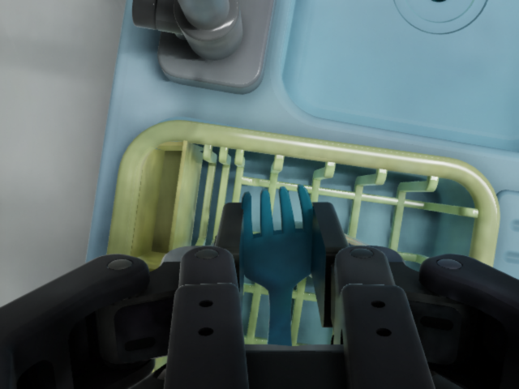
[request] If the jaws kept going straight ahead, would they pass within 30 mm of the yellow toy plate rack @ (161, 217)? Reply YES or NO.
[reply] NO
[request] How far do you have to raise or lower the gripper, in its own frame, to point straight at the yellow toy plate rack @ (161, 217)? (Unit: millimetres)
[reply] 46 mm down
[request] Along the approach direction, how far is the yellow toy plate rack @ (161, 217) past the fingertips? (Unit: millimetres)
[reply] approximately 139 mm
